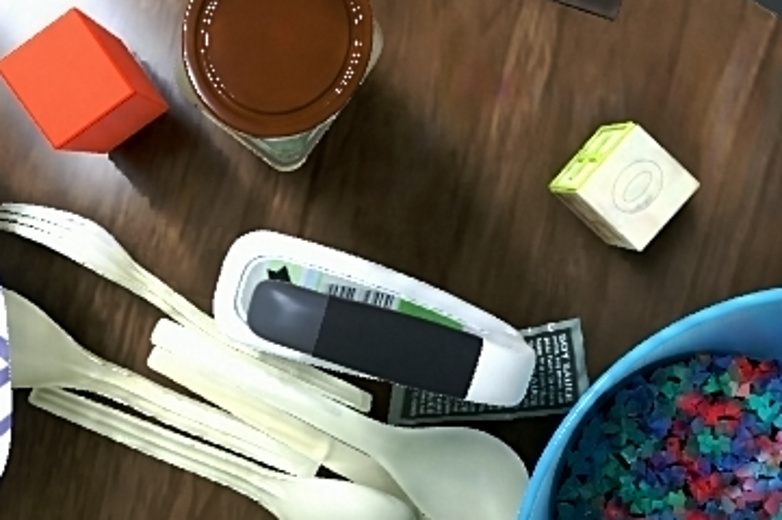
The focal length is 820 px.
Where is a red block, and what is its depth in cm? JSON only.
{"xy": [68, 102], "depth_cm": 23.2}
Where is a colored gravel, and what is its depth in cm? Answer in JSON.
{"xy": [763, 492], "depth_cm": 28.6}
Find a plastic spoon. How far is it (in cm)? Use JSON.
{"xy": [297, 503], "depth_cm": 29.8}
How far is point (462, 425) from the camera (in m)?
0.30
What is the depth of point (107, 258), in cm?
28.5
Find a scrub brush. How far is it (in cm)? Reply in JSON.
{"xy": [440, 343], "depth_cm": 23.4}
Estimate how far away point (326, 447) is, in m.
0.30
